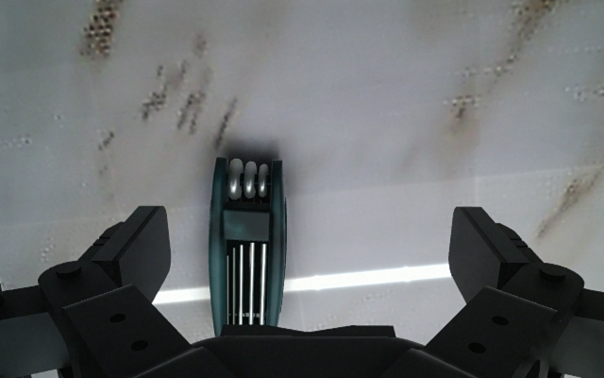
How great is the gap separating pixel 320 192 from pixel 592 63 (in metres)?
0.154

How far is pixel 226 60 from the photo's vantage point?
0.813ft

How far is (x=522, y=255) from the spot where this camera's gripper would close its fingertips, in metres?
0.064

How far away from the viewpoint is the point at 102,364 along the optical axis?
69mm

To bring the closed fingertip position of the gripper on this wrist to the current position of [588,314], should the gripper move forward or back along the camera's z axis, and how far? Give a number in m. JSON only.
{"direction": "back", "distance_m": 0.057}

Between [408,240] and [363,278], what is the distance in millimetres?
35

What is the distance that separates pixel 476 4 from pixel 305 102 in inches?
3.78

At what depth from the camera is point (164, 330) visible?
0.076 meters

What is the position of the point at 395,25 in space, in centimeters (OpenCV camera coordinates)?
(4.7, -8.1, 24.2)

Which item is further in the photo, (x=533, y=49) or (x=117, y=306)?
(x=533, y=49)

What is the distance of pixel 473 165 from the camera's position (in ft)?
0.873

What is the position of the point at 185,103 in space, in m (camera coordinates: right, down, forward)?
(-0.061, -0.045, 0.255)

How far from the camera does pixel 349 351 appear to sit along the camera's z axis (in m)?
0.080

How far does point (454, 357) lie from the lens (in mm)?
70

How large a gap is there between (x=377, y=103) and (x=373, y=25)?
39mm

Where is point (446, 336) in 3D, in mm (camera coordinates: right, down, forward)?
(22, 22, 74)

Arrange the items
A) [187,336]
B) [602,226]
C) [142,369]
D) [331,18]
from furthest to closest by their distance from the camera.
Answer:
[187,336], [602,226], [331,18], [142,369]

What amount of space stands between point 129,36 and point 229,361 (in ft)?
0.687

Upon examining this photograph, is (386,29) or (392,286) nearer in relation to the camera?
(386,29)

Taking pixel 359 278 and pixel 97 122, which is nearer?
pixel 97 122

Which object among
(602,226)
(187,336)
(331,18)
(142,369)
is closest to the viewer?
(142,369)

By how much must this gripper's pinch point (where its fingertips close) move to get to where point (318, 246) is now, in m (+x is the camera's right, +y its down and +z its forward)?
(0.007, 0.021, 0.130)

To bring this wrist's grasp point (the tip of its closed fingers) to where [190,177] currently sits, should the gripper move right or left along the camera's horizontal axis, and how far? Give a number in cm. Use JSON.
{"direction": "left", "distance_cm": 6.4}

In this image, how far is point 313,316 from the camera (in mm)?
300

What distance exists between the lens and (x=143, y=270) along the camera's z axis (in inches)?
4.99

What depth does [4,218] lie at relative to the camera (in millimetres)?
279

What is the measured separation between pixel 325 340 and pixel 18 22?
24.1cm
